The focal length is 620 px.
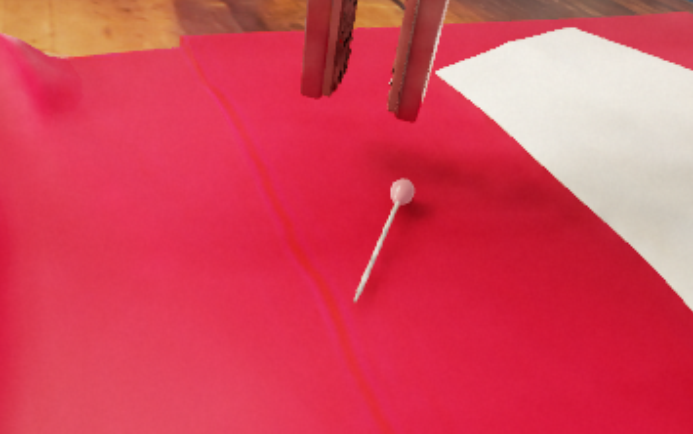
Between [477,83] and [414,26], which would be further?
[477,83]

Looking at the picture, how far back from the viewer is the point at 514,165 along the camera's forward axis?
17.6 cm

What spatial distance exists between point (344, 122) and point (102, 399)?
103mm

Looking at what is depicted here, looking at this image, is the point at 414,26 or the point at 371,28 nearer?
the point at 414,26

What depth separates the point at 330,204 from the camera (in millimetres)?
153

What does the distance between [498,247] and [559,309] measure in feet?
0.070

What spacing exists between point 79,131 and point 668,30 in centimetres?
27.4

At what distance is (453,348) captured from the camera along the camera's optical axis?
0.121m

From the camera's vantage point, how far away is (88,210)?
0.142 metres

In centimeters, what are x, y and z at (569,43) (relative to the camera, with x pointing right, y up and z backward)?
(9.6, 7.4, -25.5)

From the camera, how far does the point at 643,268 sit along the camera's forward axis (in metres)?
0.145

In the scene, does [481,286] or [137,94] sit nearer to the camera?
[481,286]

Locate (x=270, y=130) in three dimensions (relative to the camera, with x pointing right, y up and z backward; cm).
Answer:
(-2.1, 2.5, -17.6)

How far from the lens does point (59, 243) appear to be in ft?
0.438

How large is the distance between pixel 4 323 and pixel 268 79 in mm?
110

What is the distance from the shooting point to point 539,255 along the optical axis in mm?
146

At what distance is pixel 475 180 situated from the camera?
167 mm
